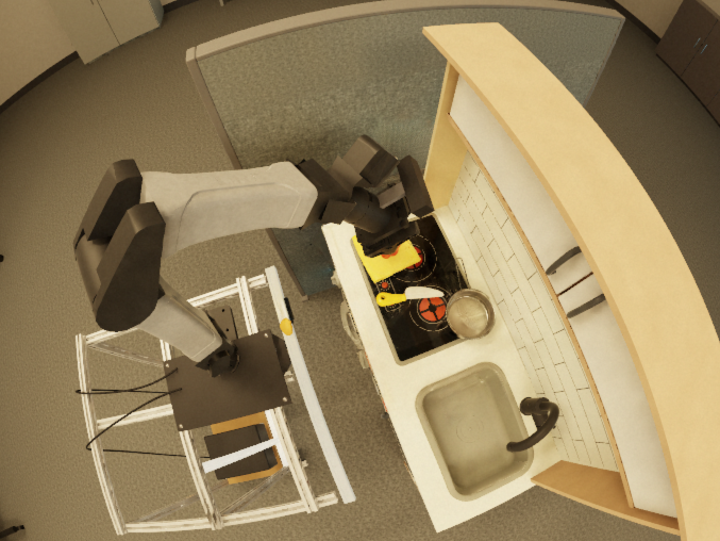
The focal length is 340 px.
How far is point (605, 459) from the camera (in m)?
0.388
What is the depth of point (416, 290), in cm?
66.0
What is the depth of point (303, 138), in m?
0.681
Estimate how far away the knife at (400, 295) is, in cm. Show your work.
Physical size ≈ 12.3 cm
Opposite edges: (376, 299), (438, 289)
Size in pixels = sqrt((438 - 376)^2 + (299 - 289)^2) = 63 px
Distance from the camera = focal length * physical size / size in pixels = 340 * 12.3 / 63 = 66.4 cm
